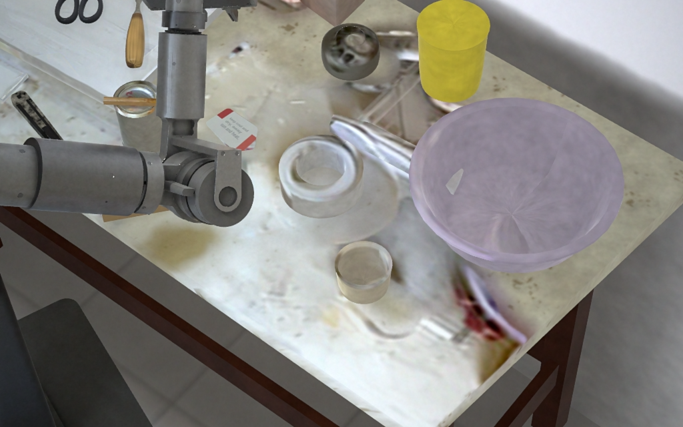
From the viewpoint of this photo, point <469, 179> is 2.04 metres away.
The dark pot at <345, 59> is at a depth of 2.14 metres.
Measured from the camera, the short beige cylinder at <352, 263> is 1.95 metres away.
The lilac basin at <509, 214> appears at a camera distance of 2.00 metres.
